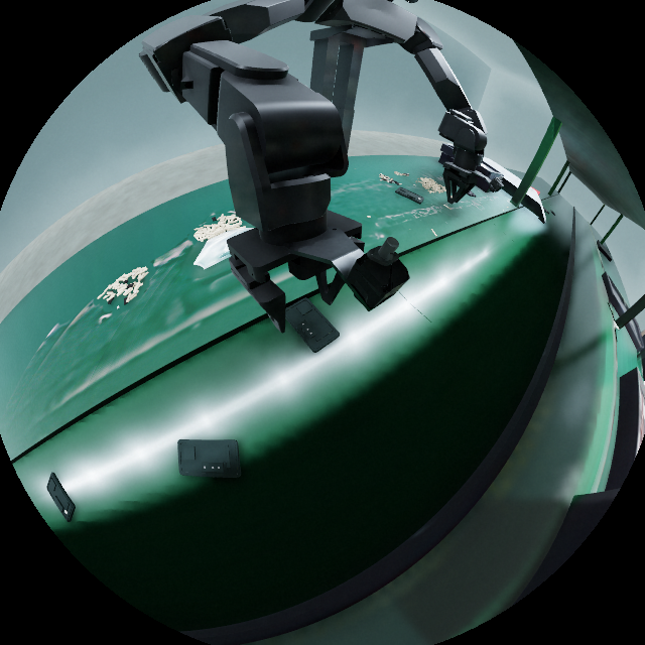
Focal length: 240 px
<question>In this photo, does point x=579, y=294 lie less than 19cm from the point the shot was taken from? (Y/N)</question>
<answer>N</answer>
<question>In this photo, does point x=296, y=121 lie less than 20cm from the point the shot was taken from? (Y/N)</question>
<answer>Y</answer>
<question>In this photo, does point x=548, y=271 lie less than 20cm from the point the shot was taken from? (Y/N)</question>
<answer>N</answer>
